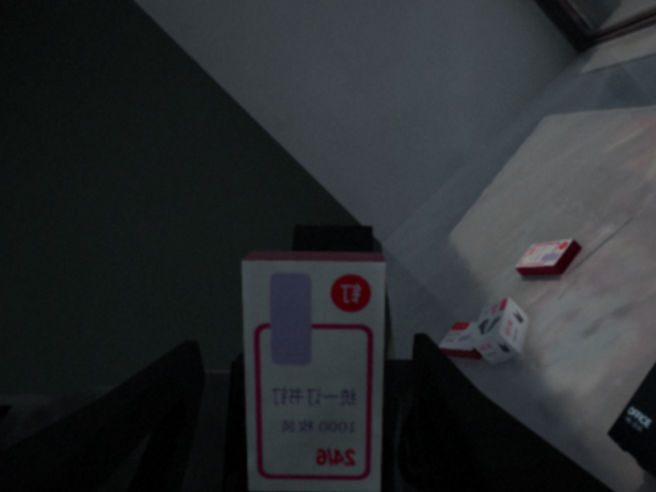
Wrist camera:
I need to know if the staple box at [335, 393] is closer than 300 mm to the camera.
yes

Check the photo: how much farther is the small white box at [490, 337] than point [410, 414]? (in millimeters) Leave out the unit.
226

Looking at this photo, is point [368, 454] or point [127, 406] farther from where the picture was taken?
point [368, 454]

